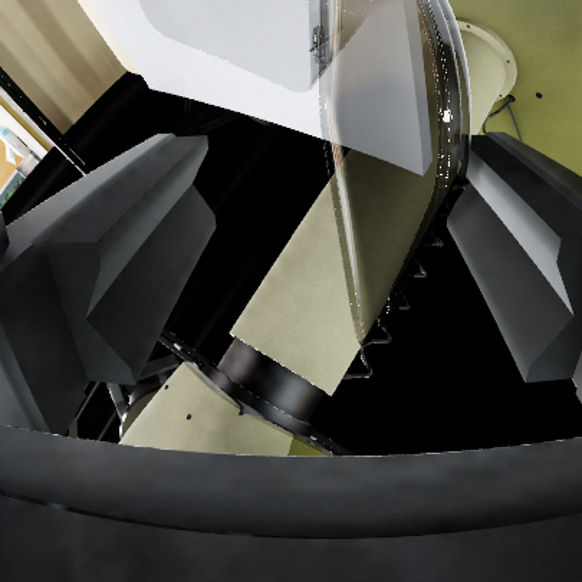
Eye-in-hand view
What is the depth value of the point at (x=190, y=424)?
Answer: 19.9 in
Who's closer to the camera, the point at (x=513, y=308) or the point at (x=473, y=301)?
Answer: the point at (x=513, y=308)
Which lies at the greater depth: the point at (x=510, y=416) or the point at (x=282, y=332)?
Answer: the point at (x=510, y=416)
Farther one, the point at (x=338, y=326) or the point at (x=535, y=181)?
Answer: the point at (x=338, y=326)
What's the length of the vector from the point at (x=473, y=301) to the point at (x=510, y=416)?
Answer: 15.4 in
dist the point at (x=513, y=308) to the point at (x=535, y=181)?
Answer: 0.8 in
